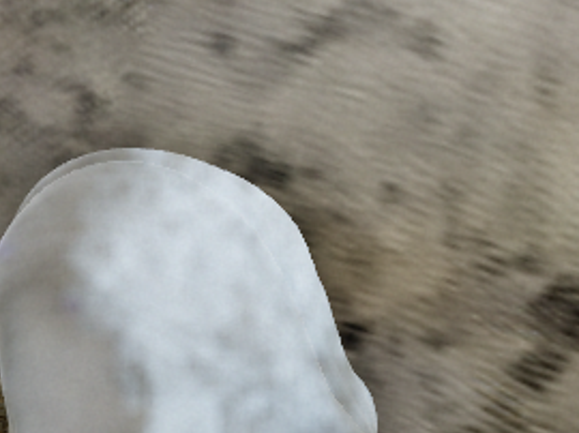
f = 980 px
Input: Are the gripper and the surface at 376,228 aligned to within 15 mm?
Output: no
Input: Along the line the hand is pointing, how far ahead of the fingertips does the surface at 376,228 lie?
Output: 12 mm
